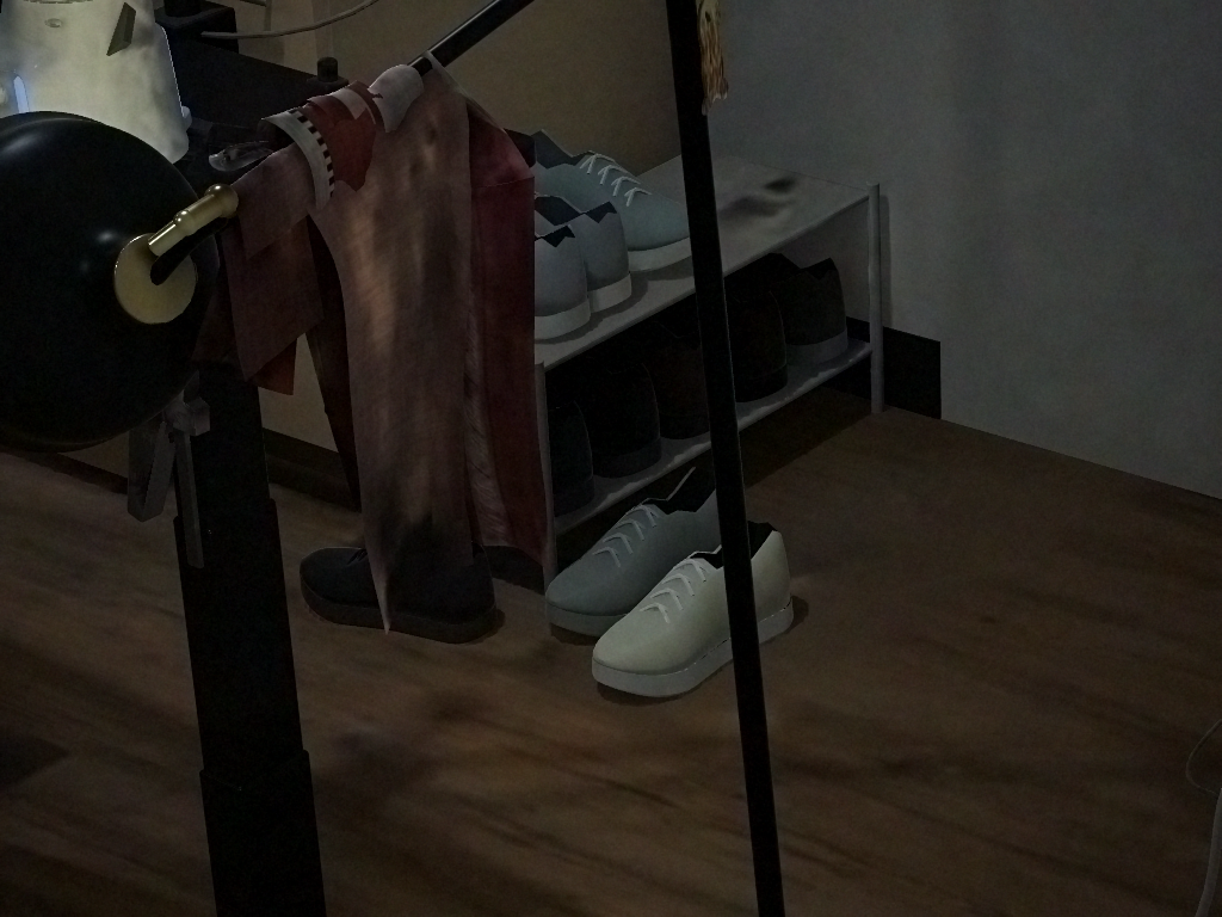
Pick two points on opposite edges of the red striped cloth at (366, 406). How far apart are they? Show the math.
Actual span ≈ 31.5 cm
Edge pixels: (353, 82), (374, 582)
Span in pixels = √((374 - 353)² + (582 - 82)²) = 500 px
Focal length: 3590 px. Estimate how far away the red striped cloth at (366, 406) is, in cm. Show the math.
Distance from the camera = focal length × actual span / span in pixels = 3590 × 31.5 / 500 = 226.2 cm
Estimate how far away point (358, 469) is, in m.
2.181
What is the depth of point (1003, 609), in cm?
389.0
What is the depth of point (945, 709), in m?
3.704
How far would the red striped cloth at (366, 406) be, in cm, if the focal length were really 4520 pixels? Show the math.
Distance from the camera = focal length × actual span / span in pixels = 4520 × 31.5 / 500 = 284.8 cm
